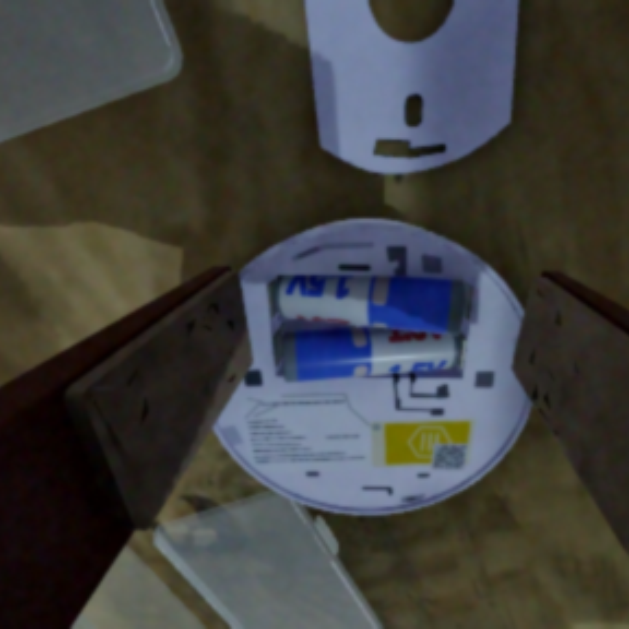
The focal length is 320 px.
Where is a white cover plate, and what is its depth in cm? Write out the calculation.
Location: (470, 99)
Endpoints: (314, 87), (513, 87)
Apparent size = 513 - 314 = 199 px
Actual size ~ 6.1 cm
Distance from the camera = focal length * actual size / apparent size = 320 * 6.1 / 199 = 9.8 cm
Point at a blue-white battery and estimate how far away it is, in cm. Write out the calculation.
Location: (315, 350)
Endpoints: (284, 356), (460, 344)
Apparent size = sqrt((460 - 284)**2 + (356 - 344)**2) = 176 px
Actual size ~ 4.8 cm
Distance from the camera = focal length * actual size / apparent size = 320 * 4.8 / 176 = 8.7 cm
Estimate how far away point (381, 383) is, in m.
0.09
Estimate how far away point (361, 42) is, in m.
0.10
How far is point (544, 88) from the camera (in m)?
0.10
